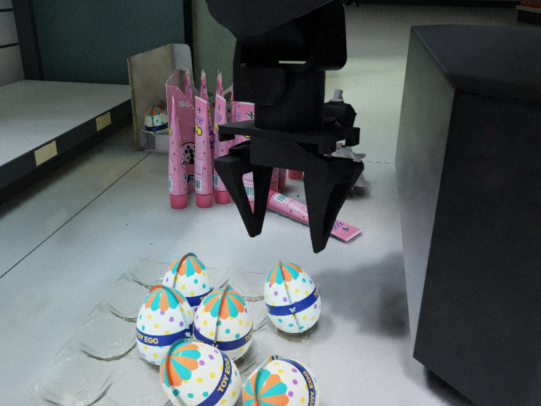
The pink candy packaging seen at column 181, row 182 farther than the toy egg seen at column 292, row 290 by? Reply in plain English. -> 26.4 centimetres behind.
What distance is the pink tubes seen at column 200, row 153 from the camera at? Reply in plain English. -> It's 69.1 centimetres away.
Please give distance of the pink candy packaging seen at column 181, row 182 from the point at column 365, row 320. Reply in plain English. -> Straight line: 33.3 centimetres.
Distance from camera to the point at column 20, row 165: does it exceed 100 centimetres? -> Nope
